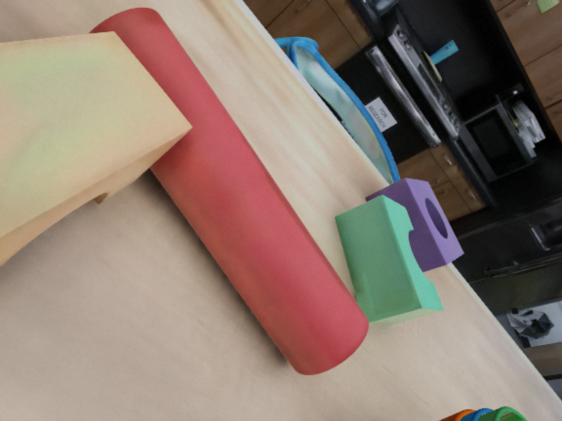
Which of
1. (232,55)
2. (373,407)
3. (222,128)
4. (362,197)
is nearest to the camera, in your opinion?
(222,128)

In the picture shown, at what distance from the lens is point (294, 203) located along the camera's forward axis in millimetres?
221

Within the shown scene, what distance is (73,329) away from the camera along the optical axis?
0.099 m

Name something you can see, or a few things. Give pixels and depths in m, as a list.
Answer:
- small green block [385, 270]: 0.220 m
- red cylinder [297, 320]: 0.134 m

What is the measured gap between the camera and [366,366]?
0.204m

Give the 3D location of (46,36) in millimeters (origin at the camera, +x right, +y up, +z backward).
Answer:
(-92, 68, -134)

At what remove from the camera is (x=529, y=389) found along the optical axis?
0.458m

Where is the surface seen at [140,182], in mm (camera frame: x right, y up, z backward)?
(-56, 11, -139)

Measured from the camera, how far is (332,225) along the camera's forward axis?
247 millimetres

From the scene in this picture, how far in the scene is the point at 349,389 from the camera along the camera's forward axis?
184 mm

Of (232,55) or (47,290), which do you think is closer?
(47,290)

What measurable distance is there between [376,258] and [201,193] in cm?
13.8

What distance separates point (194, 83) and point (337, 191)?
0.170 meters

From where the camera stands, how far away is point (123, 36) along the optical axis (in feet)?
0.388

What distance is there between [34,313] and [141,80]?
74 mm

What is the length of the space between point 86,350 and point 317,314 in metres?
0.078

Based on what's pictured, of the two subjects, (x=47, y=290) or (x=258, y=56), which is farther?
(x=258, y=56)

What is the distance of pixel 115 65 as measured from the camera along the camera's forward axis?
0.100 metres
